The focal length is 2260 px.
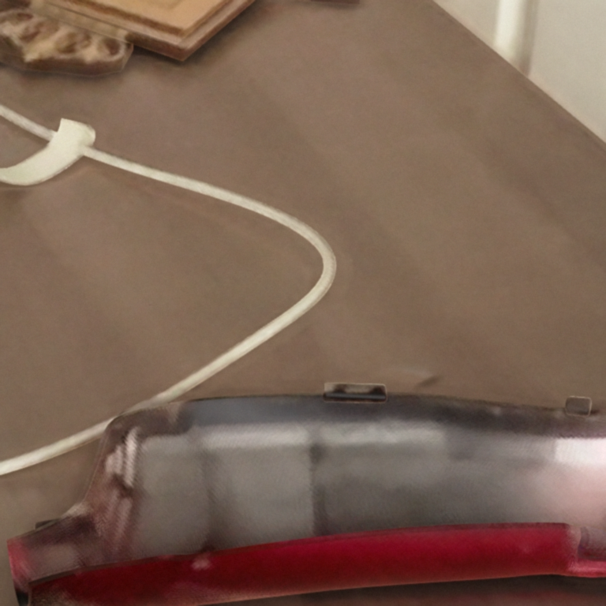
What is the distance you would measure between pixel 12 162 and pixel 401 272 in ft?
0.41

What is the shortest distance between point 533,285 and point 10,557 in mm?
198

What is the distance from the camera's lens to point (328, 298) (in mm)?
610

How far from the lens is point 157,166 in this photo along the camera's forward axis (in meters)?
0.66

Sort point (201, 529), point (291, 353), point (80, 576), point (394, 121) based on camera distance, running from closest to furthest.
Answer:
point (80, 576) → point (201, 529) → point (291, 353) → point (394, 121)

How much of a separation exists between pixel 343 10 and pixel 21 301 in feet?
0.64

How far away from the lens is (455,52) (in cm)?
72.8

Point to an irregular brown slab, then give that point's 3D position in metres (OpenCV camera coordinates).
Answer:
[56, 50], at (-0.078, -0.079, 0.711)

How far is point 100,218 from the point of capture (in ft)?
2.10

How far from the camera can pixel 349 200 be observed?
0.65m

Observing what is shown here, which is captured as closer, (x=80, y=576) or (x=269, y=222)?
(x=80, y=576)

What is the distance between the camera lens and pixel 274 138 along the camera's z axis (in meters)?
0.68

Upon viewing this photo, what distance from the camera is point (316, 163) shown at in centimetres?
66.8

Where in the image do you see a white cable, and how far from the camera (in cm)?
(62, 141), 65.9 cm

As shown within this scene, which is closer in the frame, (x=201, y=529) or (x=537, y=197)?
(x=201, y=529)

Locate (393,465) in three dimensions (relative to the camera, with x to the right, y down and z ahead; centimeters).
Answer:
(2.1, 3.8, 53.3)

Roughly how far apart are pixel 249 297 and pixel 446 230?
0.216 feet

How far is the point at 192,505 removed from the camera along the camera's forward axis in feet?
1.73

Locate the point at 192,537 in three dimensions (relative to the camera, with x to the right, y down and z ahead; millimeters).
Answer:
(-26, 54, 524)

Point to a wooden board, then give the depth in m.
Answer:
[164, 49], 0.710 m
